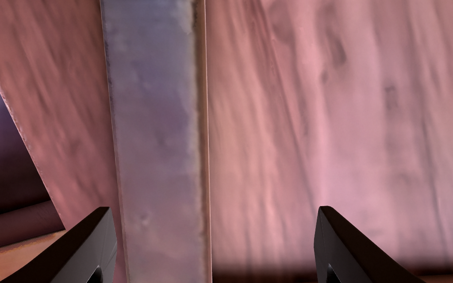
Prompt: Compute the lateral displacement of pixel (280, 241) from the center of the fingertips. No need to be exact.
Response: right 1 inch

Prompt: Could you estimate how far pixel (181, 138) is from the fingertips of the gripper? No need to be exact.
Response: about 2 inches

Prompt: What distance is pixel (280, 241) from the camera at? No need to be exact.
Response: about 8 inches

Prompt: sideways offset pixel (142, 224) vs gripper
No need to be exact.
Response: left 1 inch

